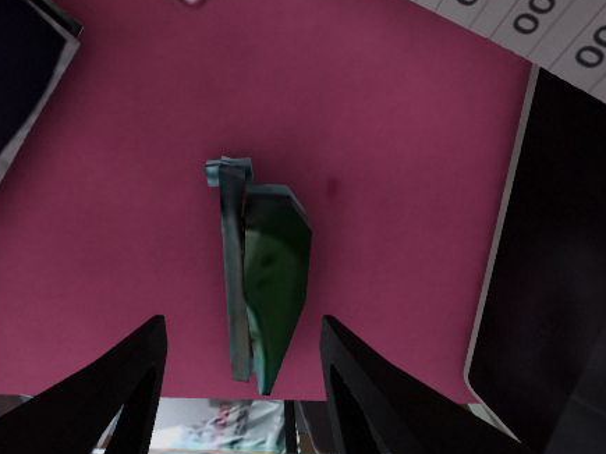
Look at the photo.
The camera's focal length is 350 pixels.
What's the camera depth reading for the spot at pixel (570, 105)? Estimated at 11.1 centimetres.
Any idea how far the small green stapler at pixel (279, 252) is from the spot at pixel (506, 39)? The distance is about 7.6 centimetres.
Tell which is farther away: the spot at pixel (410, 404) or the small green stapler at pixel (279, 252). the small green stapler at pixel (279, 252)
Along the camera's depth axis, how much farther is the spot at pixel (503, 309) than the spot at pixel (567, 117)? That's about 3.4 centimetres.
how far between the spot at pixel (410, 404) and the spot at pixel (567, 117) Around 9.4 centimetres.
What distance separates the spot at pixel (503, 309) from the spot at pixel (262, 321)? Roughly 9.1 centimetres in a straight line.
Let me know the depth of the spot at pixel (262, 321). The spot at pixel (262, 321) sits about 12.5 centimetres away.
What is the true 3D distance from the spot at pixel (71, 28) to the spot at pixel (570, 105)? Estimated: 14.0 centimetres.
